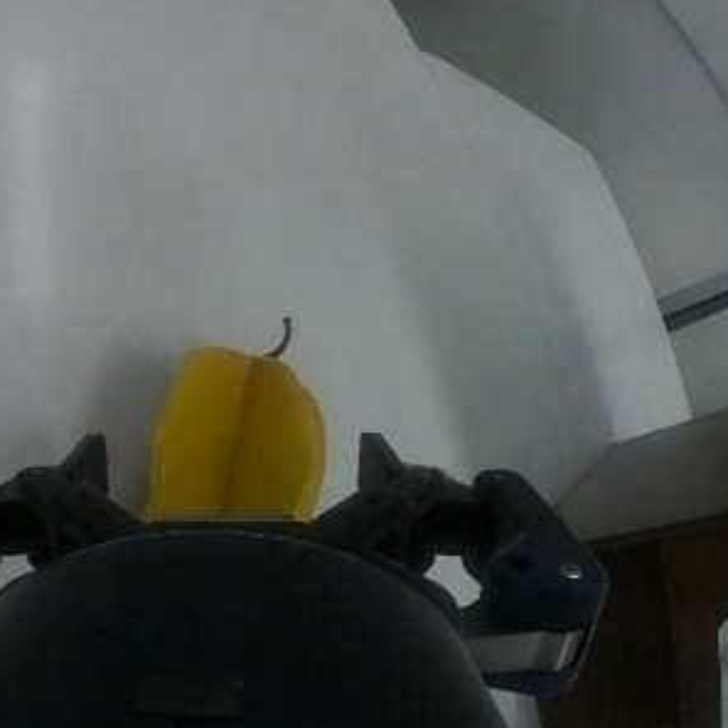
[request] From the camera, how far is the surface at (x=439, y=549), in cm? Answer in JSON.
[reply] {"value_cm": 13.7}
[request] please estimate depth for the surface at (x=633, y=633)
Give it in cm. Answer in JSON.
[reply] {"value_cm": 30.2}
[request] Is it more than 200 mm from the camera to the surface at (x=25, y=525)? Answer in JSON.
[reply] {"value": false}
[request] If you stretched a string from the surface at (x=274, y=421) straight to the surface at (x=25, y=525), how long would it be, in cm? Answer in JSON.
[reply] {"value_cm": 9.3}
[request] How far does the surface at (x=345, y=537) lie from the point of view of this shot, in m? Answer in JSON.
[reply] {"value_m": 0.098}
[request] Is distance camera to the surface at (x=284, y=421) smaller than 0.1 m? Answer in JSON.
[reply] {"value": false}
